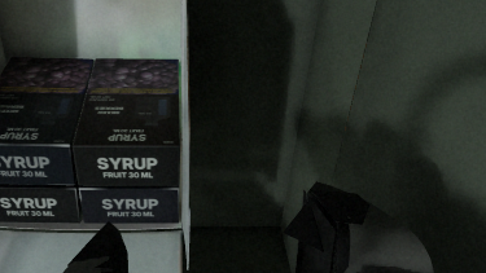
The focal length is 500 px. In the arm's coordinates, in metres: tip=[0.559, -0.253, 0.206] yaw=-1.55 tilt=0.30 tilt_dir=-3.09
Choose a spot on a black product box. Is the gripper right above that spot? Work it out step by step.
Black product box: at (140, 148)
Going straight down, the gripper lands at: (187, 15)
Error right in the picture ≈ -0.025 m
Error up in the picture ≈ -0.025 m
Picture right, in the arm's axes = (cos(yaw), sin(yaw)) = (cos(-1.55), sin(-1.55)) = (0.021, -1.000)
Picture up, in the arm's axes = (-sin(yaw), cos(yaw)) = (1.000, 0.021)
Move = error right · picture right + error up · picture up = -0.025 · (0.021, -1.000) + (-0.025) · (1.000, 0.021) = (-0.026, 0.024) m
New position = tip + move = (0.559, -0.253) + (-0.026, 0.024) = (0.533, -0.229) m
Distance to move = √((-0.026)² + 0.024²) = 0.035 m
Lined up (within 0.02 m)? 0.035 ≥ 0.02, so no
